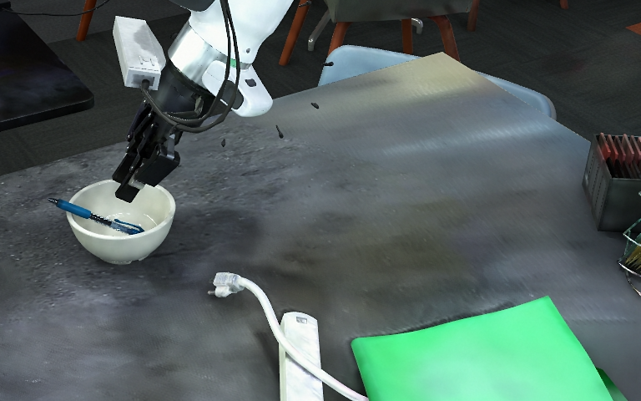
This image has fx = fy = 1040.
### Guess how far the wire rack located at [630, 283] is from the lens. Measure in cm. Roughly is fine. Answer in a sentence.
The depth of the wire rack located at [630, 283] is 129 centimetres.

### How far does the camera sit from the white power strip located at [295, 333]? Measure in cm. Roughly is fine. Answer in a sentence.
The white power strip located at [295, 333] has a depth from the camera of 114 centimetres.

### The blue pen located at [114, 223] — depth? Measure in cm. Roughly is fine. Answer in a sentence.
The distance between the lens and the blue pen located at [114, 223] is 128 centimetres.

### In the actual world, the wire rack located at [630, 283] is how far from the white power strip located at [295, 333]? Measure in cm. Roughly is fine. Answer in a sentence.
The estimated distance from the white power strip located at [295, 333] to the wire rack located at [630, 283] is 44 centimetres.

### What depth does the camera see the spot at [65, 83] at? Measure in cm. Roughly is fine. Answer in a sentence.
The distance between the lens and the spot at [65, 83] is 168 centimetres.

